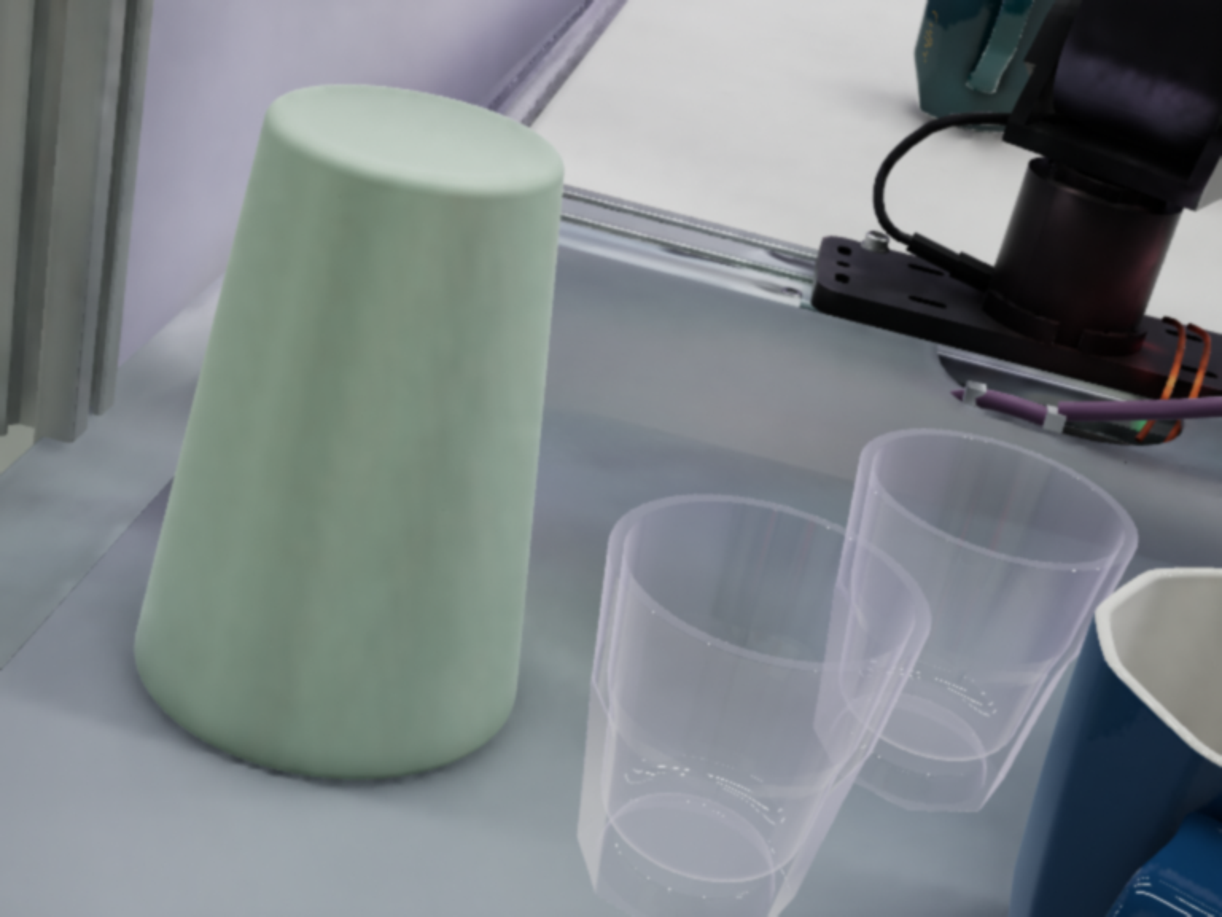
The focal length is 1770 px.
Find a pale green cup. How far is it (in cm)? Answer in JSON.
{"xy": [330, 392], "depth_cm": 34.4}
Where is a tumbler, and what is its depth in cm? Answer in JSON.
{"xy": [780, 610], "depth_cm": 37.5}
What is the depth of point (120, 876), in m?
0.336
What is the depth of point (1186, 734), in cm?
29.1
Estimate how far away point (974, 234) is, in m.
0.852
